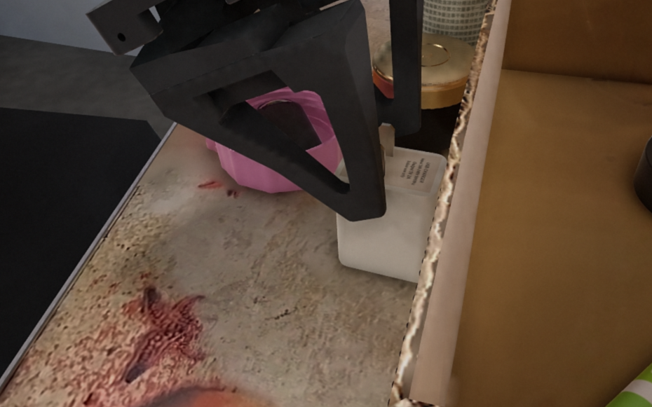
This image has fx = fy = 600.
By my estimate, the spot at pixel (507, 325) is 22.3 centimeters from the camera.
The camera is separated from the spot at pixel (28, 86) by 127.1 centimeters.
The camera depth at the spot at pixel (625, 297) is 23.0 centimeters.
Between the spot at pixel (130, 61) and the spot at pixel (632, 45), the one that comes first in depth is the spot at pixel (632, 45).
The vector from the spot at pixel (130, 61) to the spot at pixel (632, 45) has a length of 119.1 centimeters.
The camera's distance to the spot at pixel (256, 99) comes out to 32.5 centimeters.
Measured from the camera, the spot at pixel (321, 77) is 15.4 centimeters away.
